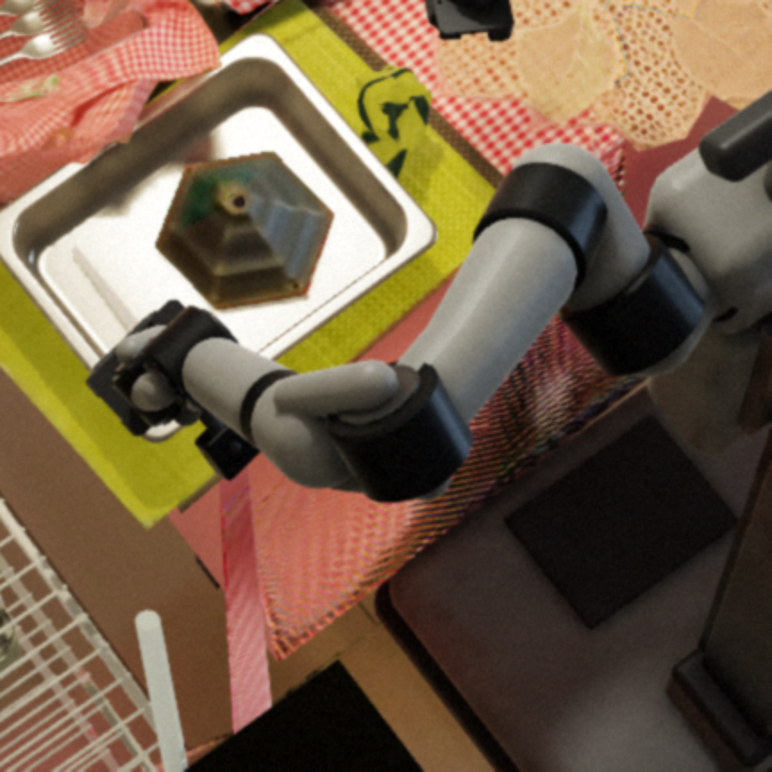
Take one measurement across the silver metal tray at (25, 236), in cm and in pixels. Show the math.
Actual size ≈ 32.2 cm
Edge pixels: (63, 339), (352, 128)
Size in the image = √((352 − 63)² + (339 − 128)²) = 358 px
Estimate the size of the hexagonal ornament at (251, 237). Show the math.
Actual size ≈ 16.3 cm
Edge pixels: (184, 169), (307, 293)
Size in the image = √((307 − 184)² + (293 − 169)²) = 175 px
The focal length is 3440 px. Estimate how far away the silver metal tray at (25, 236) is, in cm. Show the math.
Distance = focal length × actual size / size in the image = 3440 × 32.2 / 358 = 309.4 cm
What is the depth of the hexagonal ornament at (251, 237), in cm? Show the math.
Distance = focal length × actual size / size in the image = 3440 × 16.3 / 175 = 320.4 cm
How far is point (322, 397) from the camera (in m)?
2.410
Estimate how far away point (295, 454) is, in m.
2.431
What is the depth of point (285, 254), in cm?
306.9
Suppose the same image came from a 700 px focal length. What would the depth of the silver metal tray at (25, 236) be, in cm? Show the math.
Distance = focal length × actual size / size in the image = 700 × 32.2 / 358 = 63.0 cm
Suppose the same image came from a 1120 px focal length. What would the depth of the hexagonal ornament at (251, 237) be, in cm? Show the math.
Distance = focal length × actual size / size in the image = 1120 × 16.3 / 175 = 104.3 cm
